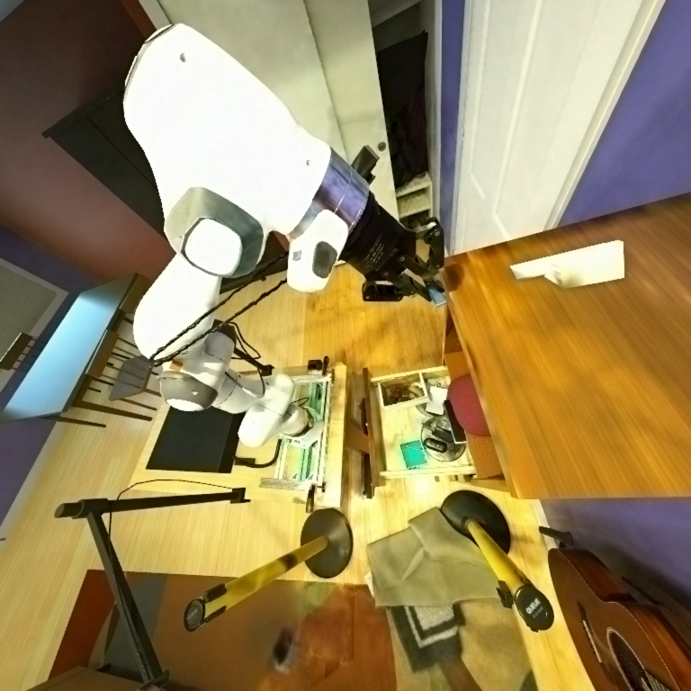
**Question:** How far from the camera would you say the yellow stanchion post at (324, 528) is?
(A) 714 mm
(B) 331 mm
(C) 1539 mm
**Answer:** C

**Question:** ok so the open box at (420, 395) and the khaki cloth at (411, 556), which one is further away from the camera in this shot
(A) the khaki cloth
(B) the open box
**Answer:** A

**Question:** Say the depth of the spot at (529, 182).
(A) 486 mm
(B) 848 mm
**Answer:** B

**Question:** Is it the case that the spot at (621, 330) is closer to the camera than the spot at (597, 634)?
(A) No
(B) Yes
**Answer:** B

